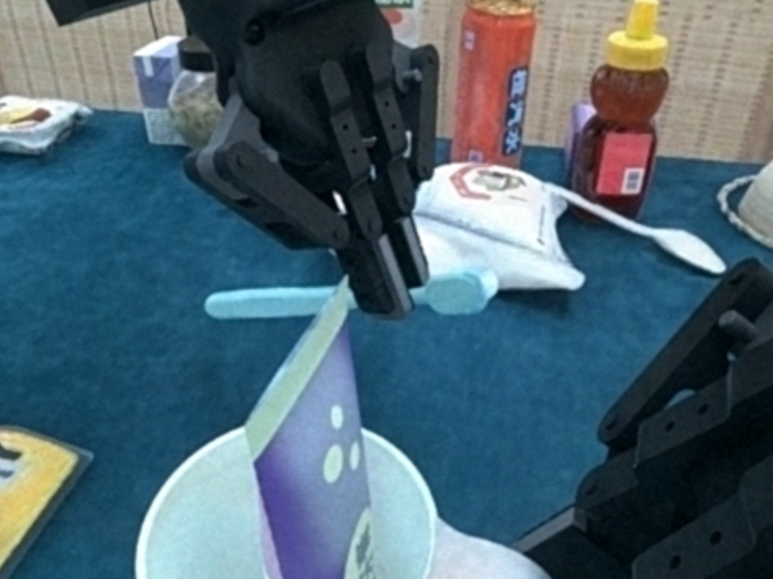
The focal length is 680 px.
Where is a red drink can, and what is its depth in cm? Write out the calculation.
Location: (486, 121)
Edges: (456, 77), (529, 84)
Span in the image = √((529 − 456)² + (84 − 77)²) = 73 px
Physical span ≈ 5.8 cm
Depth = focal length × physical span ÷ span in the image = 680 × 5.8 ÷ 73 = 54.0 cm
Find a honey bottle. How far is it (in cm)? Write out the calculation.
Location: (615, 170)
Edges: (604, 209), (633, 70)
Span in the image = √((633 − 604)² + (209 − 70)²) = 142 px
Physical span ≈ 10.5 cm
Depth = focal length × physical span ÷ span in the image = 680 × 10.5 ÷ 142 = 50.3 cm
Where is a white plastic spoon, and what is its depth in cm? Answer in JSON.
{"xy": [705, 254], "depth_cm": 48.1}
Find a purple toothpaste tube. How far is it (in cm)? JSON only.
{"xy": [308, 498], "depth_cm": 14.6}
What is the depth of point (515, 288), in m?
0.444
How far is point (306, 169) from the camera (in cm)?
26.5
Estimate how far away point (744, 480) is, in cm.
11.2
